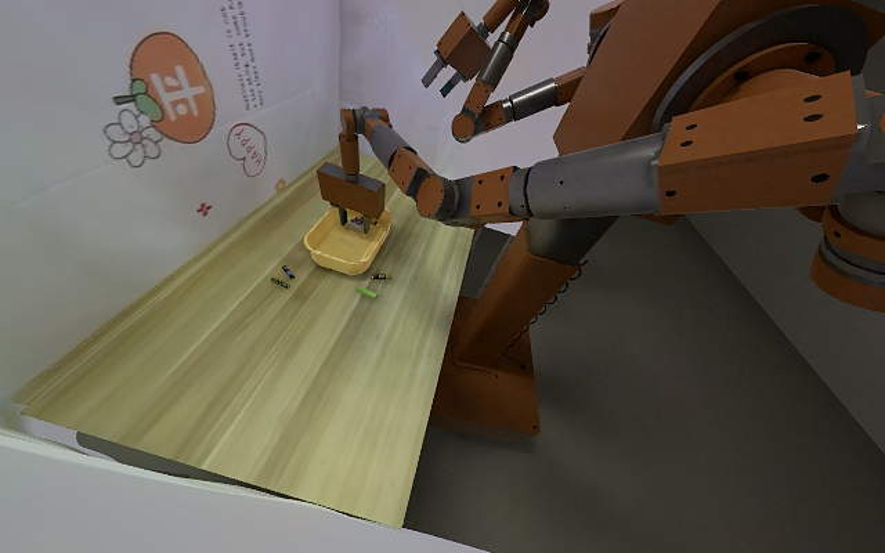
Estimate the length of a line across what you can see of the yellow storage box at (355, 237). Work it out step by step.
True size ≈ 17.5 cm
Edges: (322, 218), (378, 251)
Apparent size = sqrt((378 - 322)^2 + (251 - 218)^2) = 65 px
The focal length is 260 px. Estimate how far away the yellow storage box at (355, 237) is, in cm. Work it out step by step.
Distance = focal length * true size / apparent size = 260 * 17.5 / 65 = 70.0 cm
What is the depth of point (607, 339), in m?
1.719
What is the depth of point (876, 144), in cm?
14.6
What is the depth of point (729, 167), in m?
0.174
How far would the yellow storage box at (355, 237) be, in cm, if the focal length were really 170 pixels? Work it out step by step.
Distance = focal length * true size / apparent size = 170 * 17.5 / 65 = 45.8 cm
